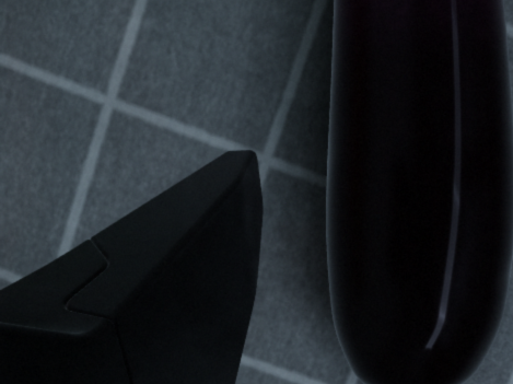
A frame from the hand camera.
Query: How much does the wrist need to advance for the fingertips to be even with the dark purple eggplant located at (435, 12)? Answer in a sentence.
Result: Along where the gripper points, the separation between its tips and the dark purple eggplant located at (435, 12) is 3.8 cm.
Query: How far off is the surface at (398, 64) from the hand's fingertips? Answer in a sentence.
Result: From the end effector fingertips to the surface at (398, 64) it is 3.5 cm.
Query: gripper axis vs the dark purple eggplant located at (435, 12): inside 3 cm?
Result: yes
